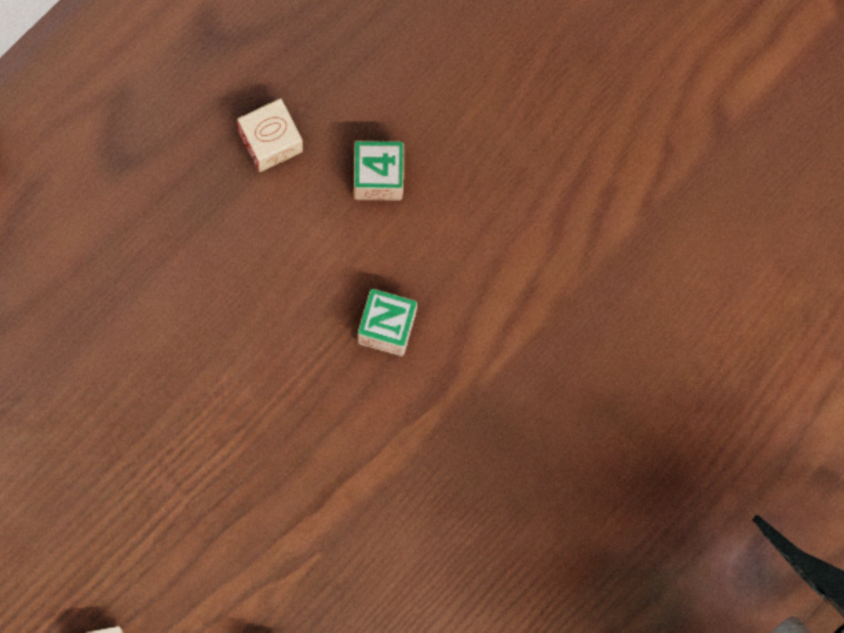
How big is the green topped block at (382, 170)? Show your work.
True size ≈ 3.0 cm
Edge pixels: (354, 170), (403, 170)
Apparent size = 403 − 354 = 49 px
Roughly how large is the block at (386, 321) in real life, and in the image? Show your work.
True size ≈ 3.5 cm
Edge pixels: (379, 349), (394, 294)
Apparent size = √((394 − 379)² + (349 − 294)²) = 57 px
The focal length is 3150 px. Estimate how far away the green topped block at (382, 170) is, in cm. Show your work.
Depth = focal length × true size ÷ apparent size = 3150 × 3.0 ÷ 49 = 192.9 cm
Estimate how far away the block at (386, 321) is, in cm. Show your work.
Depth = focal length × true size ÷ apparent size = 3150 × 3.5 ÷ 57 = 193.4 cm
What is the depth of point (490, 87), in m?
1.942
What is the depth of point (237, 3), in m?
1.949
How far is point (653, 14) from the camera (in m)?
1.955
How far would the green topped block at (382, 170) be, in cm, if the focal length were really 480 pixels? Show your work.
Depth = focal length × true size ÷ apparent size = 480 × 3.0 ÷ 49 = 29.4 cm
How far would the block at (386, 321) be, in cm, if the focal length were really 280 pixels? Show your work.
Depth = focal length × true size ÷ apparent size = 280 × 3.5 ÷ 57 = 17.2 cm
